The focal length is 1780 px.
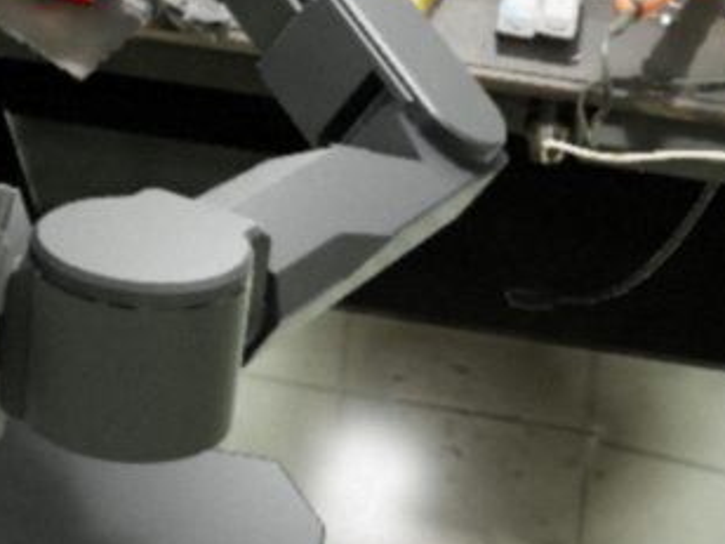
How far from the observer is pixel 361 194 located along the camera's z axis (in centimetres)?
112.5

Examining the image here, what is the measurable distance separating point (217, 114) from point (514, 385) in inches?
21.92

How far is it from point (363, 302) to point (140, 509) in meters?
0.390

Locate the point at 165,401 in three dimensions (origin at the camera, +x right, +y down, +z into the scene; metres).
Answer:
(-0.102, 0.067, 0.925)

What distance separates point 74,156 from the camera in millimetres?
1921

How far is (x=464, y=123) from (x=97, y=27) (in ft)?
1.325

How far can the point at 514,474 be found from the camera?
84.13 inches

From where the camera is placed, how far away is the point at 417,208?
115.5 cm

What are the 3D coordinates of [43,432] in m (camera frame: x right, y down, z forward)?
(-0.170, 0.085, 0.943)

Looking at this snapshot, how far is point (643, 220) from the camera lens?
2.130 m

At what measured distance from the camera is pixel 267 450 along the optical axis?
213.5 centimetres

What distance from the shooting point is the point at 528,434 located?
2.156 metres

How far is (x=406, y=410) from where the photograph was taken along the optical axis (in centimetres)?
216.0

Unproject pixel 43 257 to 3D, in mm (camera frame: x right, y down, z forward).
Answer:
(-165, -7, 913)

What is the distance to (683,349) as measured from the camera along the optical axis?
2.072 m

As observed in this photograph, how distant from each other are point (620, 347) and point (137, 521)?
23.64 inches
